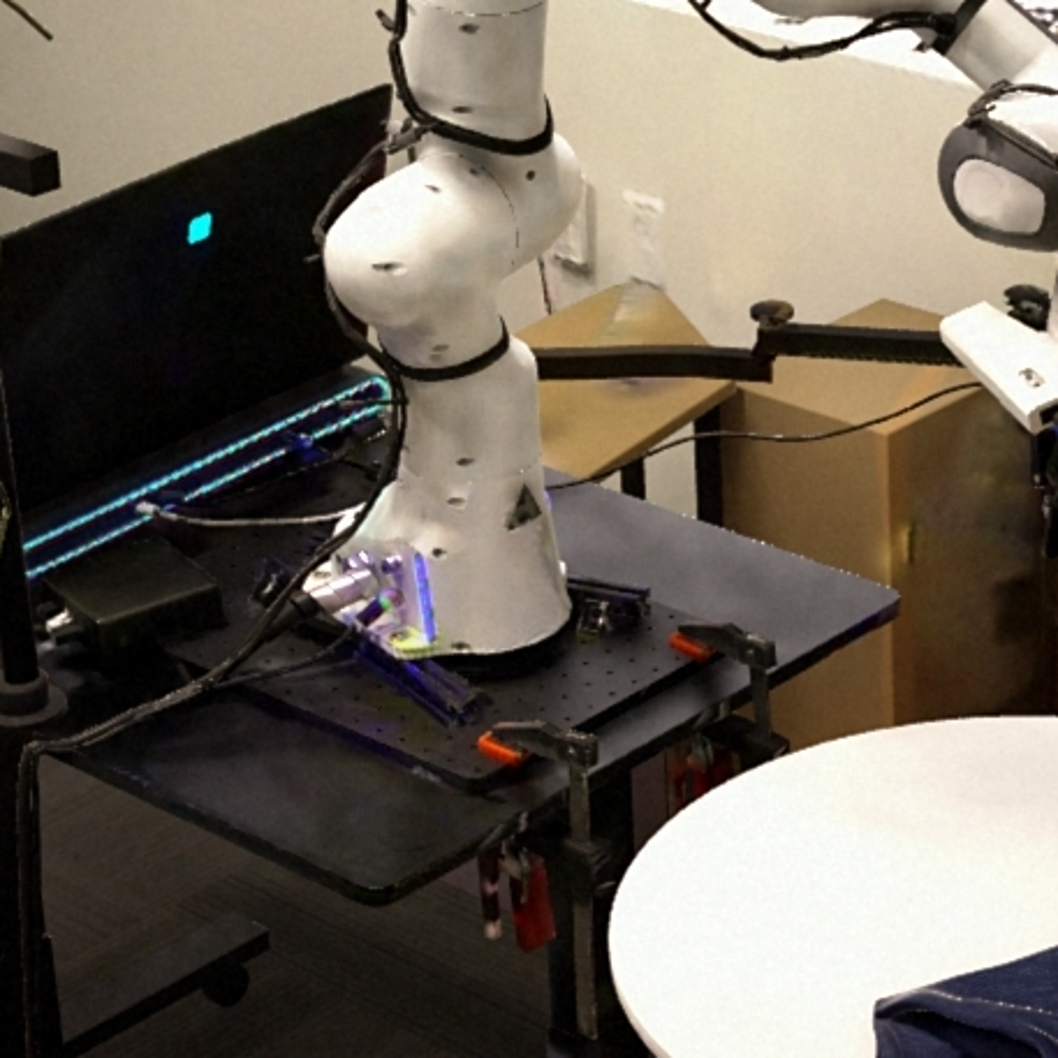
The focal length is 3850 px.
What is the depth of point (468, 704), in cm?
294.8
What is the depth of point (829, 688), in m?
4.082
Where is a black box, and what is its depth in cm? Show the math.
Location: (84, 593)
Endpoints: (46, 628), (208, 574)
Apparent size = √((208 − 46)² + (628 − 574)²) = 171 px
Real size ≈ 13.7 cm
Distance = focal length × real size / apparent size = 3850 × 13.7 / 171 = 308.5 cm
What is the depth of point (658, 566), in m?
3.205
